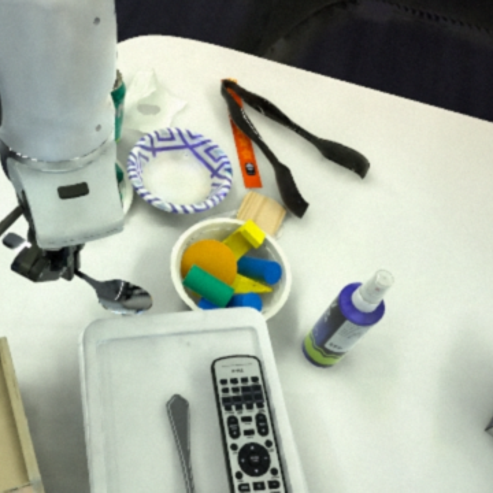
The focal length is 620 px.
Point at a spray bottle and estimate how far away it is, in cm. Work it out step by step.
Location: (359, 319)
Opposite edges: (326, 310), (358, 342)
Apparent span = sqrt((358 - 326)**2 + (342 - 310)**2) = 45 px
True span ~ 5.1 cm
Depth = focal length * true span / apparent span = 620 * 5.1 / 45 = 70.3 cm
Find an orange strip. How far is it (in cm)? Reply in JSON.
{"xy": [248, 170], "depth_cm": 92.9}
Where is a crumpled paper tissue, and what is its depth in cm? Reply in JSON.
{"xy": [148, 89], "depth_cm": 93.6}
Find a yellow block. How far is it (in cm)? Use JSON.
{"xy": [251, 236], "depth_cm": 77.7}
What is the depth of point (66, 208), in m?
0.431
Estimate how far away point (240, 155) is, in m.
0.945
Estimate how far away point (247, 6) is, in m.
2.321
